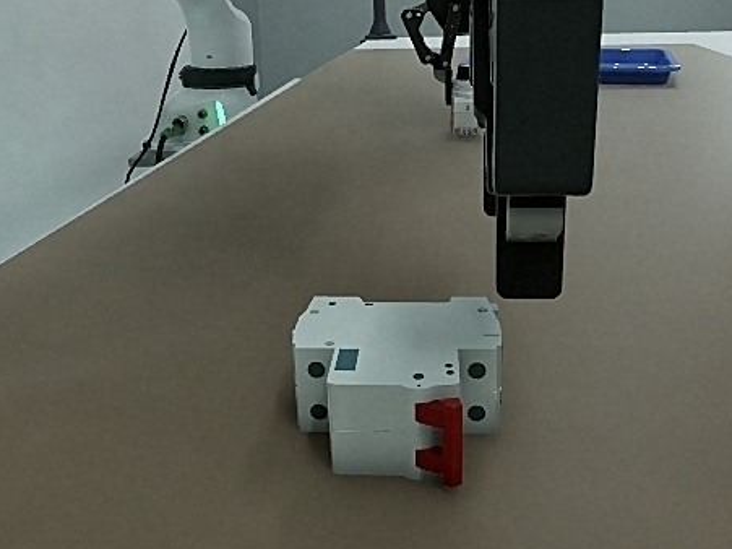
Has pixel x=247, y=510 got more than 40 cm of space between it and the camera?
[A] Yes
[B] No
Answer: B
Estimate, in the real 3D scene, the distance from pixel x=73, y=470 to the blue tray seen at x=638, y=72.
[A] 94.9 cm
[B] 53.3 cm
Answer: A
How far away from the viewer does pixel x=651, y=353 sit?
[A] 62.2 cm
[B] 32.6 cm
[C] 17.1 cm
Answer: B
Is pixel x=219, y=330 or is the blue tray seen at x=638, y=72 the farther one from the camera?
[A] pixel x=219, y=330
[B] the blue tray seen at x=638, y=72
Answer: B
